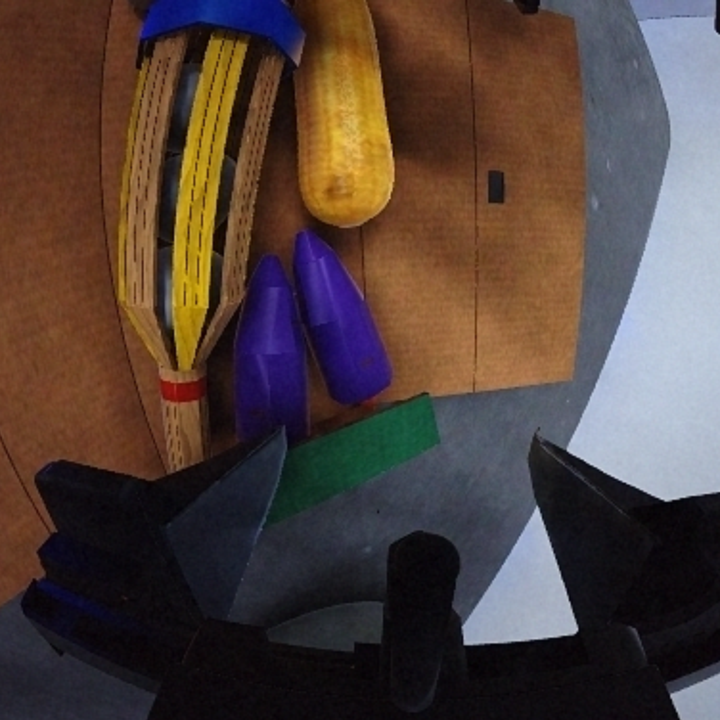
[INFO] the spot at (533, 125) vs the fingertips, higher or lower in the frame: higher
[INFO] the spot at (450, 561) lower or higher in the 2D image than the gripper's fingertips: lower
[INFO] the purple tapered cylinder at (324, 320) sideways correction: left: 4 cm
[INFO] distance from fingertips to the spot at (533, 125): 19 cm
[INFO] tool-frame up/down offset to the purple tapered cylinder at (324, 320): up: 3 cm
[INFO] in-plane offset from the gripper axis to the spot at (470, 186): right: 3 cm and up: 10 cm
